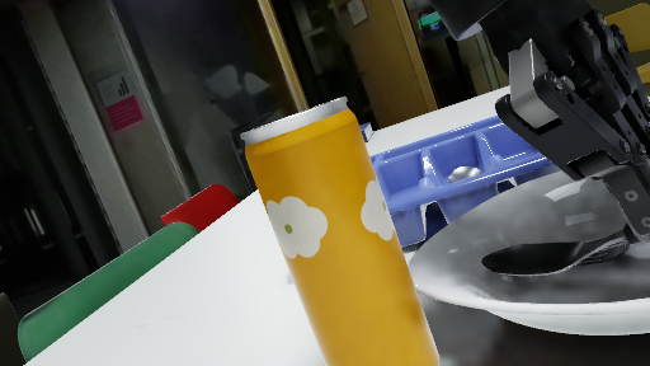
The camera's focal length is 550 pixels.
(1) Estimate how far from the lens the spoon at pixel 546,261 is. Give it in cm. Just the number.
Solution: 31.7
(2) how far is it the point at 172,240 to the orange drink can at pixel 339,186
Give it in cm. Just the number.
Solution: 78.6
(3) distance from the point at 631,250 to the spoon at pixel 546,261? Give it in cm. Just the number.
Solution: 5.6
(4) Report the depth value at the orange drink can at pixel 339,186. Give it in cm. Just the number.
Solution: 24.9
